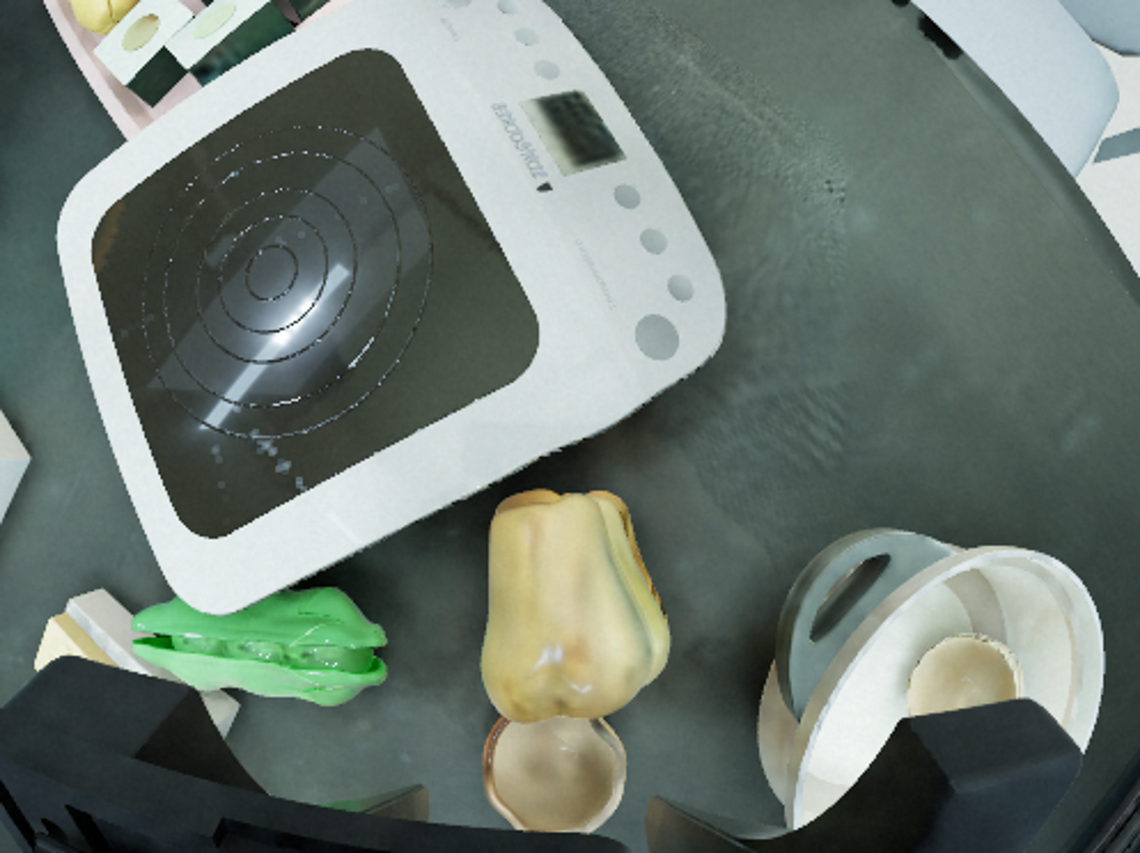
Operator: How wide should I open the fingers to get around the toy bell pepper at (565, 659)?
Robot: 4.3 cm
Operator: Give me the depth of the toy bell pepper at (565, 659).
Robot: 13.3 cm
